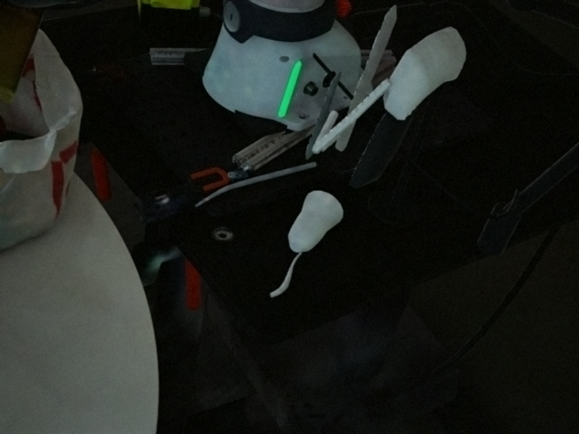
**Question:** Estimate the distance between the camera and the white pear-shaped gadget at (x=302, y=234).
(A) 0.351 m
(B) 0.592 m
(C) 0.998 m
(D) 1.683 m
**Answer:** (C) 0.998 m

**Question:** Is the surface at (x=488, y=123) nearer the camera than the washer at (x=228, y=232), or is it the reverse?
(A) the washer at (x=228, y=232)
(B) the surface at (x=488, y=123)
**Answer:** (A) the washer at (x=228, y=232)

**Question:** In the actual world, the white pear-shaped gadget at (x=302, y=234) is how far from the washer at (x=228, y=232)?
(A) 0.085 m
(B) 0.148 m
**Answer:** (A) 0.085 m

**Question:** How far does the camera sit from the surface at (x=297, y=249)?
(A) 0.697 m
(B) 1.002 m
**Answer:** (B) 1.002 m

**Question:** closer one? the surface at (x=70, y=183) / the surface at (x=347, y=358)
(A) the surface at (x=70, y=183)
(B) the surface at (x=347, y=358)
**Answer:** (A) the surface at (x=70, y=183)

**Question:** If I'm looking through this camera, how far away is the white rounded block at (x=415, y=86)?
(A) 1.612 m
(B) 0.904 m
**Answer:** (B) 0.904 m

